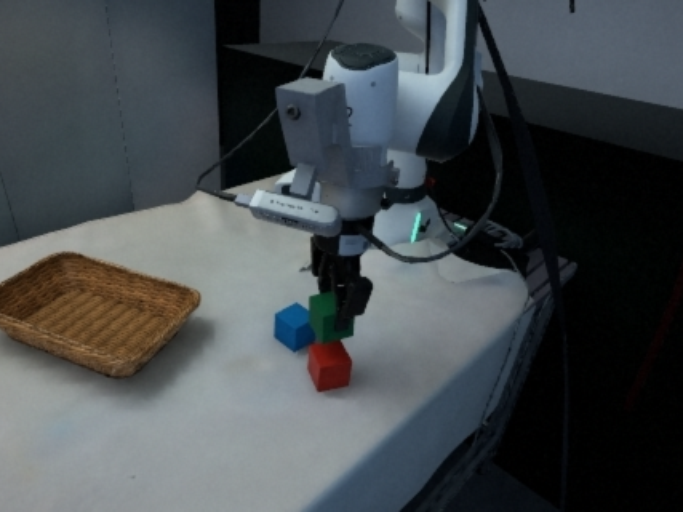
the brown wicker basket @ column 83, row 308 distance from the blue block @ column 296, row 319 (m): 0.364
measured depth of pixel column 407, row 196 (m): 1.001
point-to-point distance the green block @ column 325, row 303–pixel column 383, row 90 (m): 0.297
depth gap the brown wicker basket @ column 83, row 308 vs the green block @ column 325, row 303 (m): 0.123
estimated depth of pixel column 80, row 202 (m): 1.602
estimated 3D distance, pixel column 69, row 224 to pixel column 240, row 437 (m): 1.322
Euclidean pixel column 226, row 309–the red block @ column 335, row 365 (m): 0.258
